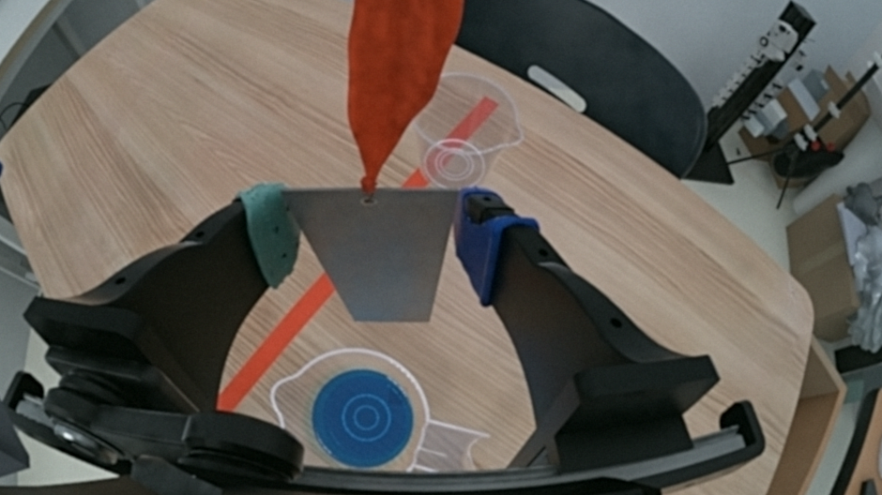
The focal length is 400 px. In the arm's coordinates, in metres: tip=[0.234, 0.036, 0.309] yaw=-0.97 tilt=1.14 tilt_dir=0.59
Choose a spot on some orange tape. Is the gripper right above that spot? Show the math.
Orange tape: pixel (256, 369)
Going straight down, the gripper lands at: (395, 335)
Error right in the image ≈ -0.121 m
Error up in the image ≈ -0.036 m
Image right, in the arm's axes = (cos(yaw), sin(yaw)) = (cos(-0.97), sin(-0.97)) = (0.565, -0.825)
Image up, in the arm's axes = (-sin(yaw), cos(yaw)) = (0.825, 0.565)
Move = error right × image right + error up × image up = -0.121 × (0.565, -0.825) + (-0.036) × (0.825, 0.565) = (-0.098, 0.079) m
Target = tip + move = (0.234, 0.036) + (-0.098, 0.079) = (0.136, 0.115) m
Distance to move = √((-0.098)² + 0.079²) = 0.126 m
Lined up (within 0.02 m)? 0.126 ≥ 0.02, so no
